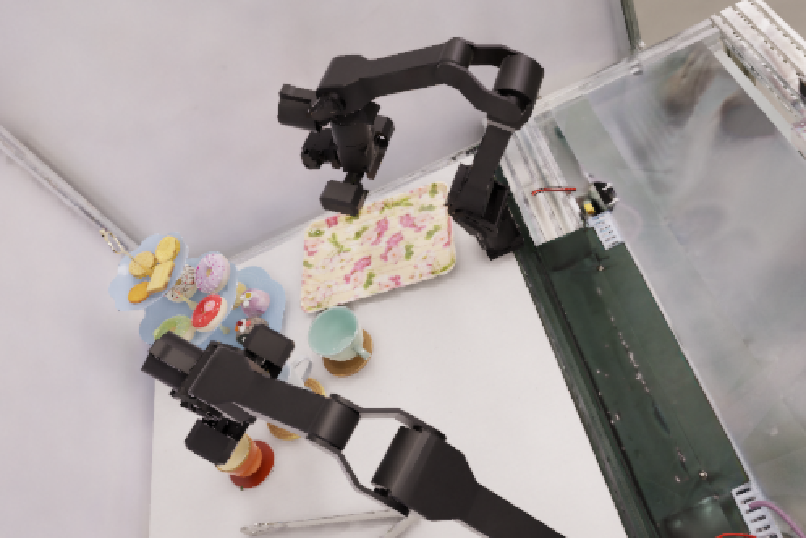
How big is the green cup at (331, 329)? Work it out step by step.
Actual size ≈ 9.2 cm
Edges: (325, 309), (343, 361)
Apparent size = √((343 - 325)² + (361 - 309)²) = 55 px
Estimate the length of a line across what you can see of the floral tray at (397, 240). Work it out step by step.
Actual size ≈ 29.6 cm
Edges: (302, 268), (452, 224)
Apparent size = √((452 - 302)² + (268 - 224)²) = 156 px
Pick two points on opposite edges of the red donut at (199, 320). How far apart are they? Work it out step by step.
Actual size ≈ 6.6 cm
Edges: (198, 330), (220, 296)
Apparent size = √((220 - 198)² + (330 - 296)²) = 40 px
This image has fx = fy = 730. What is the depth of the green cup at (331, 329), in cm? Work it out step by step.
Depth = focal length × actual size / apparent size = 730 × 9.2 / 55 = 122.1 cm
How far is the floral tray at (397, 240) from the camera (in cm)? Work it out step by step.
Depth = focal length × actual size / apparent size = 730 × 29.6 / 156 = 138.5 cm
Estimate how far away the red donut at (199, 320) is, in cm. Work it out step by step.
Depth = focal length × actual size / apparent size = 730 × 6.6 / 40 = 120.5 cm
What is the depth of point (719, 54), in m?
1.35
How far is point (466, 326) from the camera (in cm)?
115.5
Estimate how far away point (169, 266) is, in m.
1.17
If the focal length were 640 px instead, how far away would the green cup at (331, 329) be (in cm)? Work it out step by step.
Depth = focal length × actual size / apparent size = 640 × 9.2 / 55 = 107.1 cm
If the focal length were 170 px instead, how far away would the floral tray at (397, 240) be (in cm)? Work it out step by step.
Depth = focal length × actual size / apparent size = 170 × 29.6 / 156 = 32.3 cm
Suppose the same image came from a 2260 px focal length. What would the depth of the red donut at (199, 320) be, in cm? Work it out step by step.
Depth = focal length × actual size / apparent size = 2260 × 6.6 / 40 = 372.9 cm
